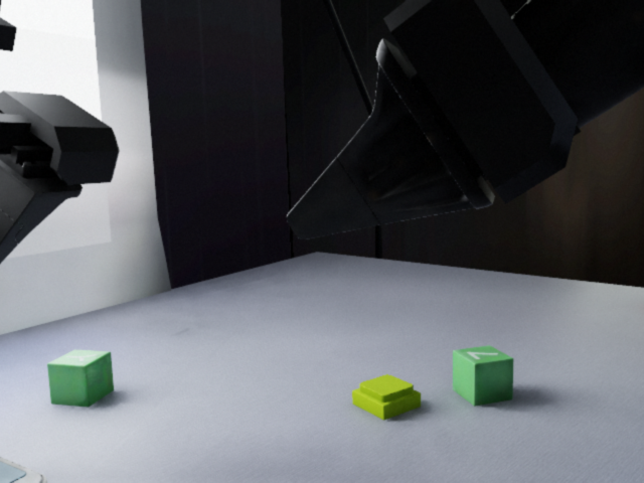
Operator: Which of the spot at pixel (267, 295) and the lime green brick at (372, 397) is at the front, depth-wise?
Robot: lime green brick at (372, 397)
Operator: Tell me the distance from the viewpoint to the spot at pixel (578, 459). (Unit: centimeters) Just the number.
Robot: 32.0
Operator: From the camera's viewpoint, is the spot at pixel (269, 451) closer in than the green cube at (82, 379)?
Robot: Yes
